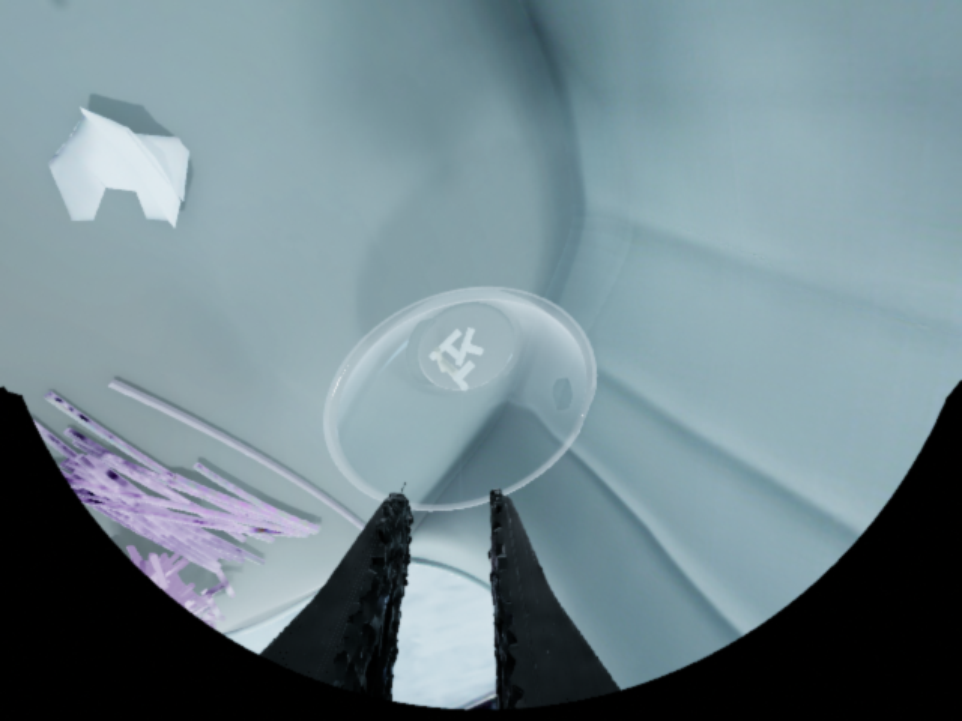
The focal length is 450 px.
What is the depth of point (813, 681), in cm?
1.4
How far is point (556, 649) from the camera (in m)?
0.07
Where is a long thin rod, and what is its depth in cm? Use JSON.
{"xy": [257, 457], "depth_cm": 21.6}
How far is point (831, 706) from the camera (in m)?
0.01
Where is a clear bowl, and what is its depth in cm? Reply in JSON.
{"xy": [375, 400], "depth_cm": 19.4}
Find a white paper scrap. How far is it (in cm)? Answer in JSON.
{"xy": [110, 147], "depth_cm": 13.4}
